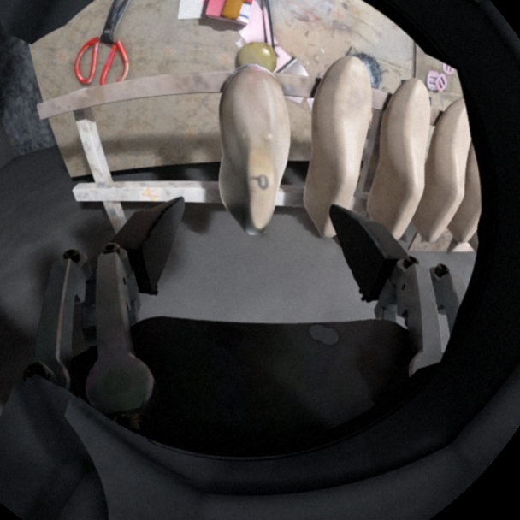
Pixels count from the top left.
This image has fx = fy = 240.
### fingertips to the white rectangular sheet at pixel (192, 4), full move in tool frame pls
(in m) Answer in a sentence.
Head 0.101 m to the left, 0.252 m up and 0.335 m forward.

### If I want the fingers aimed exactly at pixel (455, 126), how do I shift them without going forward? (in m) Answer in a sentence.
0.237 m to the right and 0.070 m up should do it.

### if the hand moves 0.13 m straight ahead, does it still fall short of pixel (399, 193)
No.

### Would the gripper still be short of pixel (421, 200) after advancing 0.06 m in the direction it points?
Yes.

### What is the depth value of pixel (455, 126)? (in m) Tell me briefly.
0.167 m or so.

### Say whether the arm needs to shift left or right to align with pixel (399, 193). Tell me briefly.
Right, that's it.

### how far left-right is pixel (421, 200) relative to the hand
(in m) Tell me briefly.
Probably 0.231 m to the right.

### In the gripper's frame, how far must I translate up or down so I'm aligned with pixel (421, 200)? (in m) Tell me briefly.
Move 0.037 m down.

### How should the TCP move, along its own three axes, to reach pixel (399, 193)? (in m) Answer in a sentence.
Shift 0.165 m to the right, 0.021 m down and 0.095 m forward.

